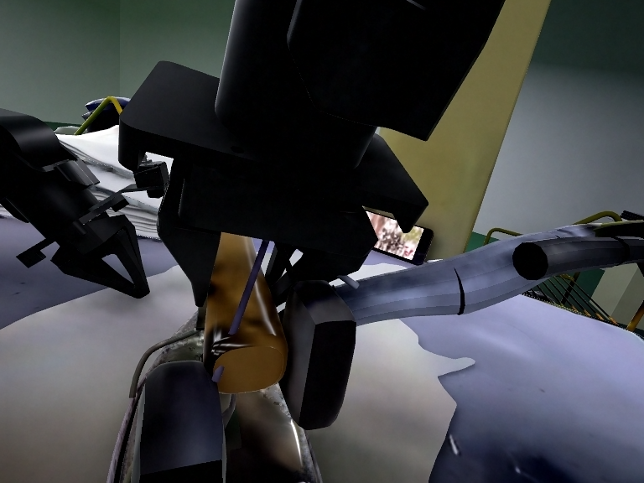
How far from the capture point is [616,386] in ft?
1.326

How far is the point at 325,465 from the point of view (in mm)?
231

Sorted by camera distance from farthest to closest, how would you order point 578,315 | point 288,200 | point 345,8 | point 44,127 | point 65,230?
1. point 578,315
2. point 44,127
3. point 65,230
4. point 288,200
5. point 345,8

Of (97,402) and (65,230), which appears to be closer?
(97,402)

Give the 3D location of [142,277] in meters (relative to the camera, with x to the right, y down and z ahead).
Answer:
(-0.192, 0.039, 0.359)

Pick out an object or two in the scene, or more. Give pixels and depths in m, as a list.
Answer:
- grey steam hose (558,251): 0.136 m

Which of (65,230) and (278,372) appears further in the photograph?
(65,230)

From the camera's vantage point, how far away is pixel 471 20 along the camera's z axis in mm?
88

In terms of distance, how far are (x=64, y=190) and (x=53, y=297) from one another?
0.393 feet

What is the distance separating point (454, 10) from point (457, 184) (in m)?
0.609

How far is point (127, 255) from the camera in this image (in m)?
0.337

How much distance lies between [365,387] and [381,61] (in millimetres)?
291

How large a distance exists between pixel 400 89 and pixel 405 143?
617 millimetres

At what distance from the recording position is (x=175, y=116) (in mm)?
100

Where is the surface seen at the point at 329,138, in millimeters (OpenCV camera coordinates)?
(2, -31, 102)

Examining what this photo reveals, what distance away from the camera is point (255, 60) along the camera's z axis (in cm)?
9.2

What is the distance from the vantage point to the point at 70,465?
0.653 feet

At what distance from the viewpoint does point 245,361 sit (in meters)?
0.120
